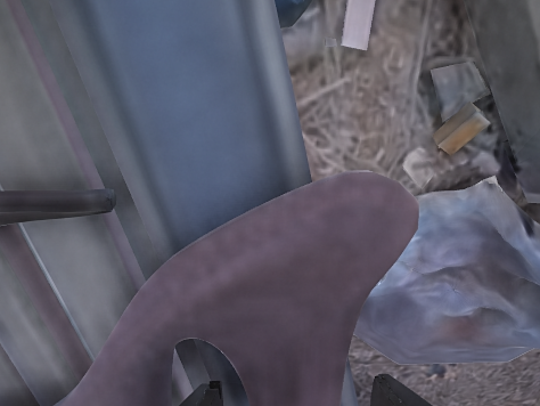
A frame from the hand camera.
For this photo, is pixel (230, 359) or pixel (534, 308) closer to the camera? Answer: pixel (230, 359)
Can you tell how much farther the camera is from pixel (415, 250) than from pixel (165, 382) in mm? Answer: 347
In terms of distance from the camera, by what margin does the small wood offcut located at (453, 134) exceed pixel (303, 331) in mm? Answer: 336
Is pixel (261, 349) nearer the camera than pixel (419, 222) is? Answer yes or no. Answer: Yes
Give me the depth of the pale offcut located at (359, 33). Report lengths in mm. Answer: 409
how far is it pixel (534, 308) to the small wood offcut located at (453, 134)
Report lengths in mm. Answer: 227
